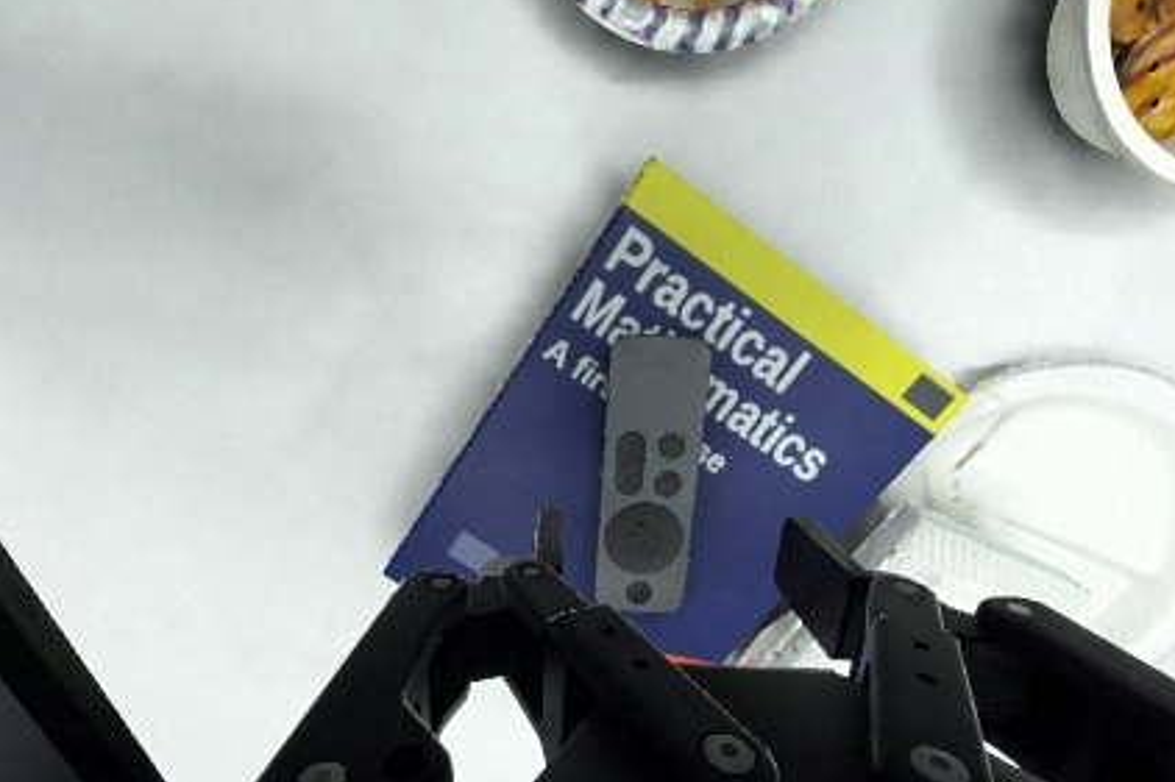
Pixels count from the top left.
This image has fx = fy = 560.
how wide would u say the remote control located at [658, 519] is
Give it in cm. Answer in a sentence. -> The physical width of the remote control located at [658, 519] comes out to 5 centimetres.
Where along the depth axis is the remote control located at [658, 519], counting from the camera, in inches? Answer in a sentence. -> From the viewpoint of this photo, the remote control located at [658, 519] is 11 inches away.
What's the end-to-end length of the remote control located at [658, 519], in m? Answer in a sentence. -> The overall length of the remote control located at [658, 519] works out to 0.14 metres.
